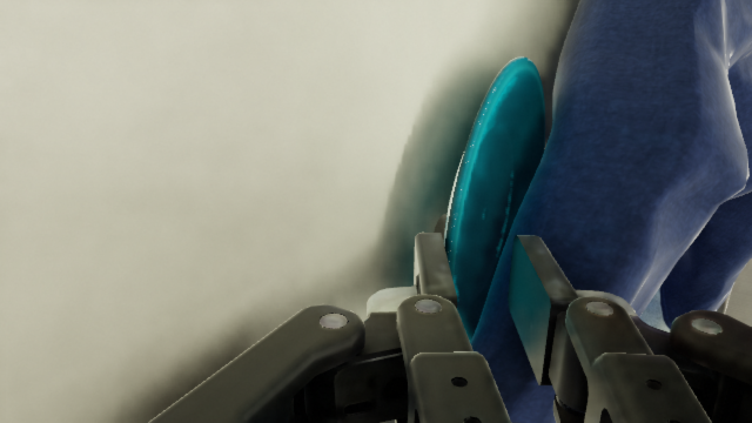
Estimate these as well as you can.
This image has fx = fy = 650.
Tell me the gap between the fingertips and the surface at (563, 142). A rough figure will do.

Roughly 2 inches.

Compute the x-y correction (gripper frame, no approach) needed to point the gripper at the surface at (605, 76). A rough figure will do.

2 inches right, 2 inches up.

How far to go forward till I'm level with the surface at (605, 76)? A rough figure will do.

Roughly 2 inches.

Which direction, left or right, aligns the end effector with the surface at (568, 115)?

Right.

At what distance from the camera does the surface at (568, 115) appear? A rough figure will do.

Roughly 8 inches.

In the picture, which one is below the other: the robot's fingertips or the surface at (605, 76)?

The robot's fingertips.

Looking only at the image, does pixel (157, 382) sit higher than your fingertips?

No.

